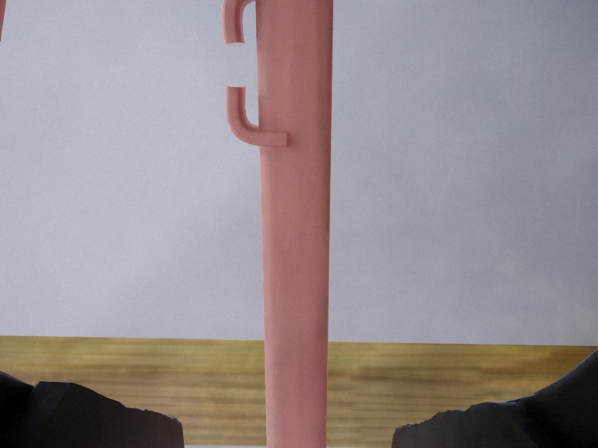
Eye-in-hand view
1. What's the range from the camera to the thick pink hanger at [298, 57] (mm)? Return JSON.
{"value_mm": 108}
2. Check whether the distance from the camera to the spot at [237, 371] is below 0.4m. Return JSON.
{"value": true}
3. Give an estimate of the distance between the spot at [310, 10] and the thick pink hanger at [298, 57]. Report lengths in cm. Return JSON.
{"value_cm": 1.0}
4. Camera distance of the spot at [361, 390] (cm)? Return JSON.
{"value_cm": 18.7}
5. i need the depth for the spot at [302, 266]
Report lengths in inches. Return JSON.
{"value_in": 4.8}
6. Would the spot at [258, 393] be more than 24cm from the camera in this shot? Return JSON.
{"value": false}
